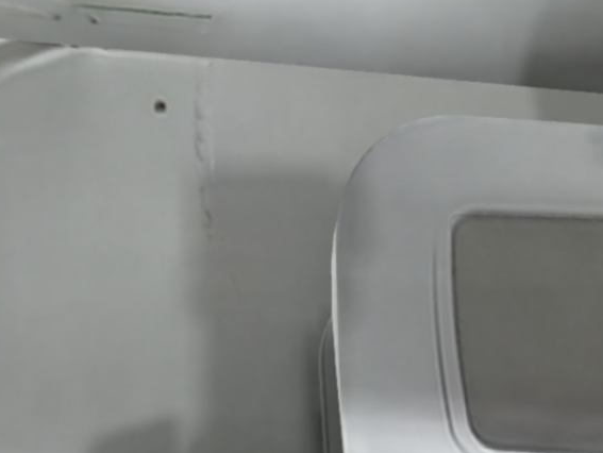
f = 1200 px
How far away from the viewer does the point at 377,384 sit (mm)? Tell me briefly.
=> Somewhere near 319 millimetres.
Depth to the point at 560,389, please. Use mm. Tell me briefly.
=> About 327 millimetres.
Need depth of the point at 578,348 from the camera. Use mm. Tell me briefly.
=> Maybe 335 millimetres.
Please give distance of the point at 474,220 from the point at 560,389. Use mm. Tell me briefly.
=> About 57 millimetres.
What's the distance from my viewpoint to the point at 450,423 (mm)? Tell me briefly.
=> Maybe 315 millimetres.
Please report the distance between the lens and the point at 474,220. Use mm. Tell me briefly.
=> Around 356 millimetres.
